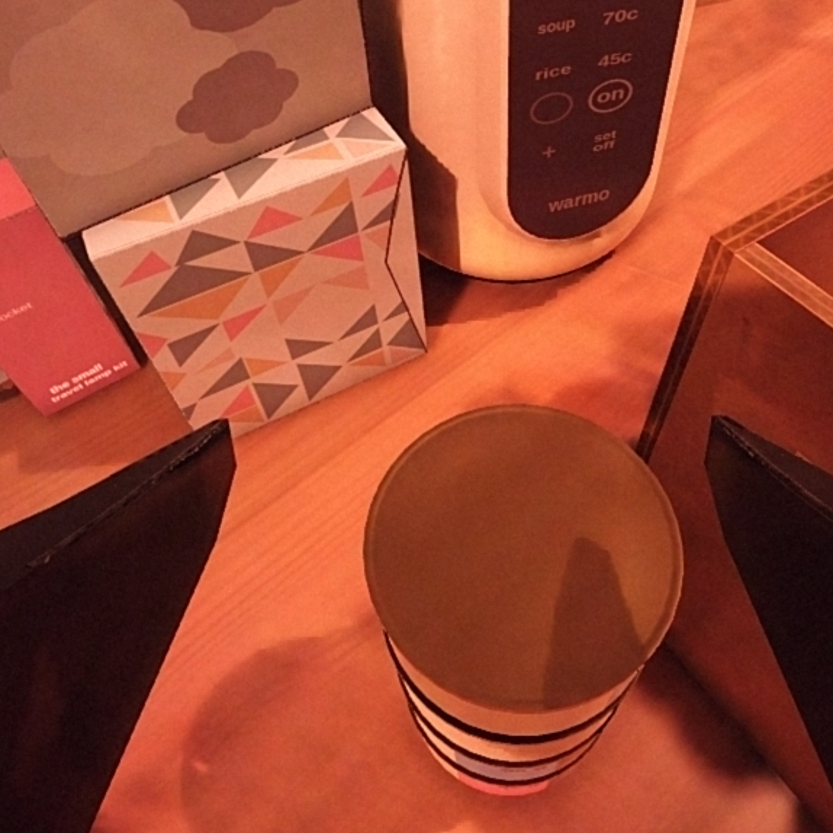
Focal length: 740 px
1. What's the straight-line gap from fingertip to the box at [60, 343]?
About 24.9 centimeters
2. So is the patterned box at [331, 282] left of the fingers, or right of them?
Left
3. Quick one: fingertip distance to the can at [494, 504]?
About 3.4 centimeters
4. Relative to the claw's center line in the wrist camera, how far up or down is the spot at pixel [589, 495]?
Down by 2.6 centimeters
5. Should the end effector go left or right so it's aligned with the spot at pixel [691, 466]?
Right
6. vertical gripper-frame offset to the spot at pixel [691, 466]?
Down by 3.9 centimeters
